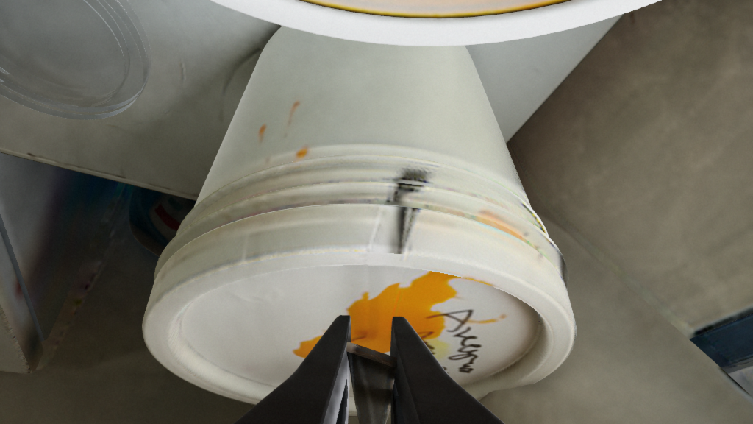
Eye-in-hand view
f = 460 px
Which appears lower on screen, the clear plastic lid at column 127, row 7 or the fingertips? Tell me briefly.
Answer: The fingertips are lower in the camera image.
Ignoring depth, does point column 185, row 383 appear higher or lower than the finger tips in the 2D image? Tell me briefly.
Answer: In the 2D image, point column 185, row 383 appears lower than the finger tips.
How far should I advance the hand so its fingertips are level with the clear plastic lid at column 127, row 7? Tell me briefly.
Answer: 221 millimetres forward.
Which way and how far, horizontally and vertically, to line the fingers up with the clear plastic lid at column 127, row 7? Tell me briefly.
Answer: Move 150 millimetres left and 64 millimetres up.
